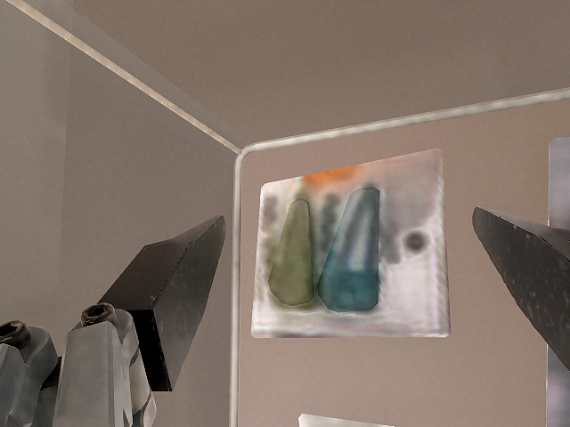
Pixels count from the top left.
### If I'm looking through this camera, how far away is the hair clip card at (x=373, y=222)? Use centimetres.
13.4 centimetres

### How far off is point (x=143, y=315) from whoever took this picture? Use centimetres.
7.3 centimetres

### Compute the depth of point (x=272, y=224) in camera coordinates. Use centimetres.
15.3 centimetres

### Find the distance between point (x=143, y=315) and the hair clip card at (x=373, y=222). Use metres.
0.084 metres

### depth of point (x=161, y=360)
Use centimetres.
7.7 centimetres

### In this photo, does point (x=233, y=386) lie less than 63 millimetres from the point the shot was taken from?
No

